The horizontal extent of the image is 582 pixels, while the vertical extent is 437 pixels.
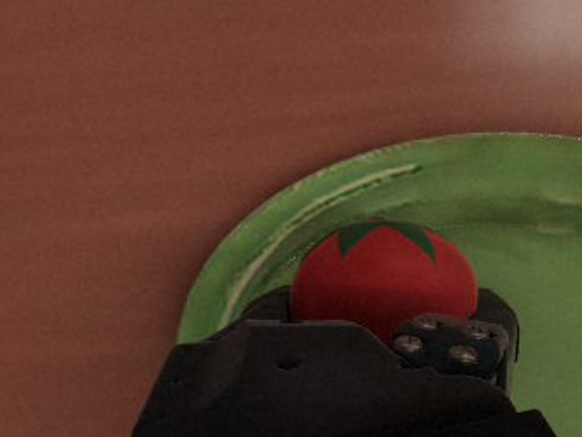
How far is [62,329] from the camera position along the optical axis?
0.842 ft

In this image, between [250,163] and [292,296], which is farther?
[250,163]

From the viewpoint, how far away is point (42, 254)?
271 millimetres

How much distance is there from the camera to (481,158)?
23.4 centimetres

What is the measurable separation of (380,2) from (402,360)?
215 mm

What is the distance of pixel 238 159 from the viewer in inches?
10.63

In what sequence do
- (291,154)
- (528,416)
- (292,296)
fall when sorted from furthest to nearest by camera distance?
(291,154) → (292,296) → (528,416)

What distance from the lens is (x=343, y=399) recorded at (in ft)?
0.332

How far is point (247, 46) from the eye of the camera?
0.291 meters

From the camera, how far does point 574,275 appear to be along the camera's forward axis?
22.2 centimetres

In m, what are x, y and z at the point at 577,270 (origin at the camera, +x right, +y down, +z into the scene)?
(0.102, 0.018, 0.222)

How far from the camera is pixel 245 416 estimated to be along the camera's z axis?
0.336ft

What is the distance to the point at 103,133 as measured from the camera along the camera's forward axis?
28.8cm

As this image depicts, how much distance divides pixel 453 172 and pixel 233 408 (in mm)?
158

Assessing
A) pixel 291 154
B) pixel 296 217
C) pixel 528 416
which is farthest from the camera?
pixel 291 154

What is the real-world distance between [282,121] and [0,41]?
15.4 centimetres

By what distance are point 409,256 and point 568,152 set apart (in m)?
0.102

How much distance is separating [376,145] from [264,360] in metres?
0.165

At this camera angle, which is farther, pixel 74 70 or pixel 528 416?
pixel 74 70

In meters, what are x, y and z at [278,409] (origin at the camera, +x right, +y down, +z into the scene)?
(-0.002, 0.031, 0.102)

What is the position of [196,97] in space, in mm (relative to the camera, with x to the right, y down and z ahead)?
(-42, -54, 286)

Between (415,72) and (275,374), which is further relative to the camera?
(415,72)

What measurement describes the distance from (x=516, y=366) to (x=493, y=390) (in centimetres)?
12.3
